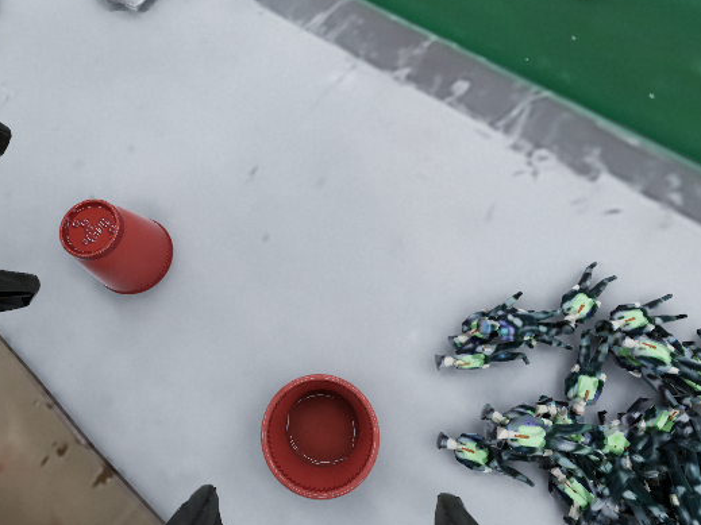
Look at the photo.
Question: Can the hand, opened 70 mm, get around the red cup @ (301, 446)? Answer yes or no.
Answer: yes

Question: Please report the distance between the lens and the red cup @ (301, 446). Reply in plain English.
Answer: The depth is 132 mm.

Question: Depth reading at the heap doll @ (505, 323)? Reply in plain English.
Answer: The heap doll @ (505, 323) sits about 129 mm away.

